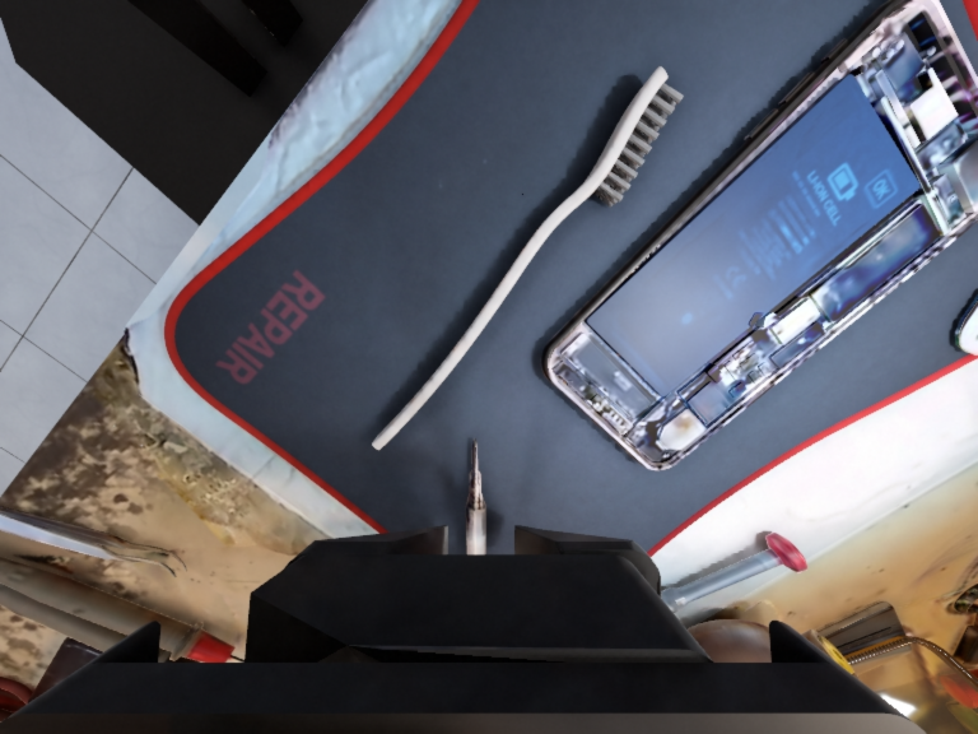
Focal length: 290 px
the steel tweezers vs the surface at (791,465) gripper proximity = The surface at (791,465).
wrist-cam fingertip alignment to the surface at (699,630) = 11.2 centimetres to the right; 5.6 centimetres down.
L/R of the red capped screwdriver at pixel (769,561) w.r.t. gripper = Right.
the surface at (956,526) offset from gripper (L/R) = 24.1 centimetres to the right.
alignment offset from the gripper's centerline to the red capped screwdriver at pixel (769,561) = 13.7 centimetres to the right; 1.4 centimetres down.
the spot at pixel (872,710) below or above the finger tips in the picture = Below.
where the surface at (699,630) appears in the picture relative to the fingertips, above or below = Below.
